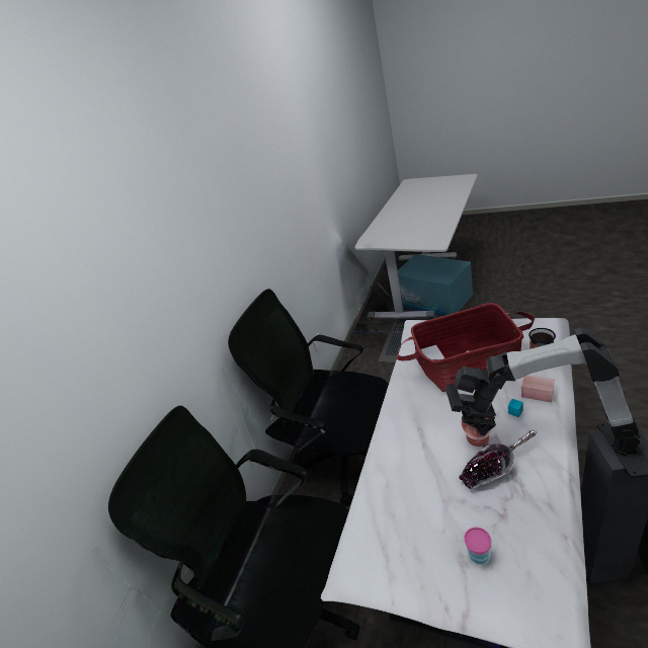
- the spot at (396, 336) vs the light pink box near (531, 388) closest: the light pink box near (531, 388)
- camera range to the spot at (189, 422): 1.63 metres
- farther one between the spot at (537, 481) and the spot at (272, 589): the spot at (272, 589)
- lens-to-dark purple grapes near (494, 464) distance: 1.35 metres
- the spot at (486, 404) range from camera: 1.30 metres
